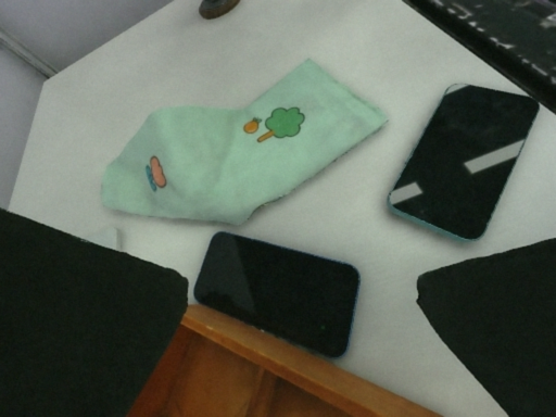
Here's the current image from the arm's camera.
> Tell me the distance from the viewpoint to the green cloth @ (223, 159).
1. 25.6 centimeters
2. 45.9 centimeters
1
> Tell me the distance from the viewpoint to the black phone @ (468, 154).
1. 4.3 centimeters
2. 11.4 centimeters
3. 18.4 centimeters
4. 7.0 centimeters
3
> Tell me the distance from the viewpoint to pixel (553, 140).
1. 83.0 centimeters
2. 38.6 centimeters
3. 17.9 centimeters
3
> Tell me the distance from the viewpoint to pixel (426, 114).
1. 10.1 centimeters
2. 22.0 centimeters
2
